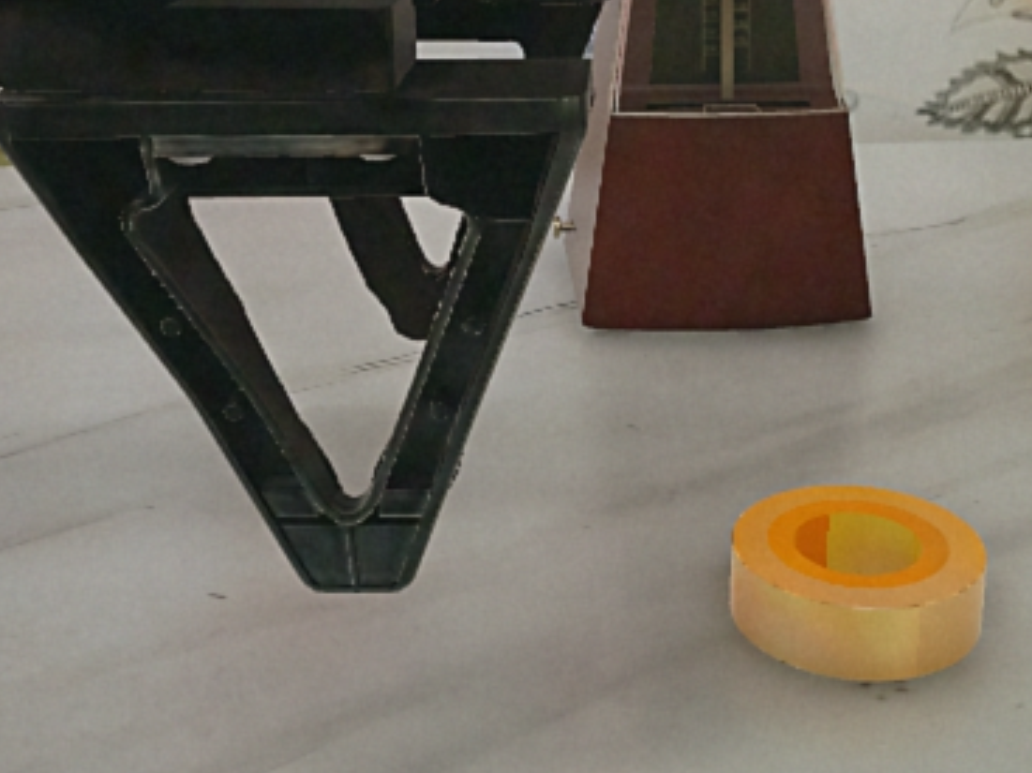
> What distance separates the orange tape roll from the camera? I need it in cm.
27.5
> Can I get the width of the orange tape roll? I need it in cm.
4.9
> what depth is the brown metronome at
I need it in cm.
45.3
